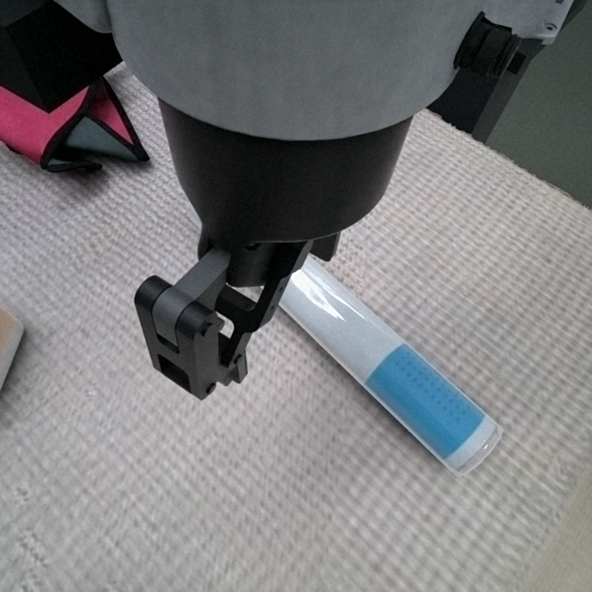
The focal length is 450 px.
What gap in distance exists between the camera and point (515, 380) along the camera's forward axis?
0.356 m

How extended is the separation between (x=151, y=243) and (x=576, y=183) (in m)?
1.502

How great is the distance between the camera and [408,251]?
408 mm

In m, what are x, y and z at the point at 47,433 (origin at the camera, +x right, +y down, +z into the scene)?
(-0.177, 0.098, 0.319)

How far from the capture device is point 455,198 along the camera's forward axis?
0.441m

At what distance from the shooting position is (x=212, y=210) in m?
0.134

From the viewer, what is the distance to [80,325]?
358 millimetres

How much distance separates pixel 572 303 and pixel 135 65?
409 mm

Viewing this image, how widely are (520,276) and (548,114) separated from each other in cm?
151.1

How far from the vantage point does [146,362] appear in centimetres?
34.6

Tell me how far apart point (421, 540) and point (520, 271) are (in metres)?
0.245

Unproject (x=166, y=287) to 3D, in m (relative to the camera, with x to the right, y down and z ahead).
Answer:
(-0.041, -0.003, 0.142)

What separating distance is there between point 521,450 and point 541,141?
1509mm

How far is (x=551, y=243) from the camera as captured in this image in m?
0.421

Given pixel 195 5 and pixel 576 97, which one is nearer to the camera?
pixel 195 5

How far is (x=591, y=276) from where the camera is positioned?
1.333ft

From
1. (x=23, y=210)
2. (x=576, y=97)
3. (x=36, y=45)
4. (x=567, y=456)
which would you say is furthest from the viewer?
(x=576, y=97)

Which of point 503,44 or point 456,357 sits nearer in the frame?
point 503,44

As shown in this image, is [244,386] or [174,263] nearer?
[244,386]

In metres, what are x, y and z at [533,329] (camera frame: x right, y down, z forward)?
(0.200, 0.028, 0.378)

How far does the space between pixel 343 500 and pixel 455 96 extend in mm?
564

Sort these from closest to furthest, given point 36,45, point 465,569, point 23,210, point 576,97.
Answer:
point 36,45
point 465,569
point 23,210
point 576,97

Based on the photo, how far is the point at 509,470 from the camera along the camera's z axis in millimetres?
323
